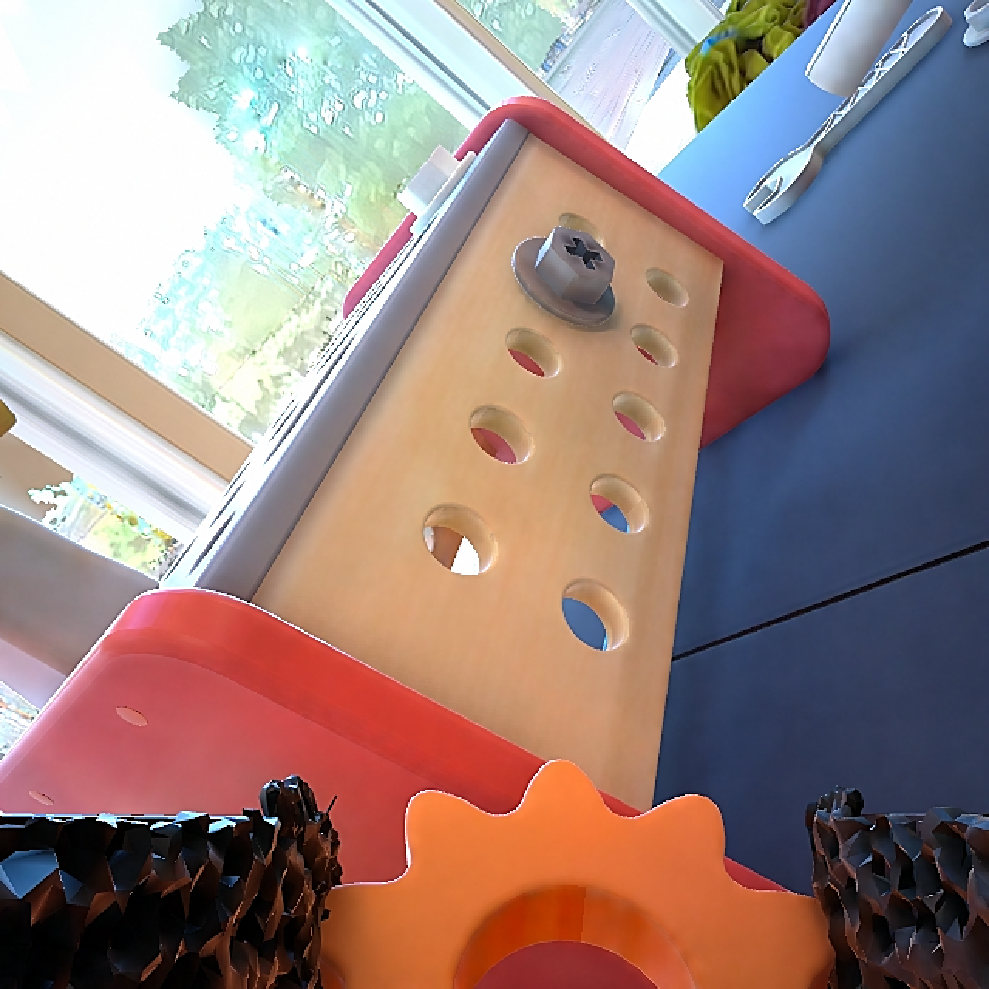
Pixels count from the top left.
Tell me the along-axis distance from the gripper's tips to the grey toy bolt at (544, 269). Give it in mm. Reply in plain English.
The gripper's remaining advance to be level with the grey toy bolt at (544, 269) is 150 millimeters.

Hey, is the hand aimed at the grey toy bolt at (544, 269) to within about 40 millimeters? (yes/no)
no

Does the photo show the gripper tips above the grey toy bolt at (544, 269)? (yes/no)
No.

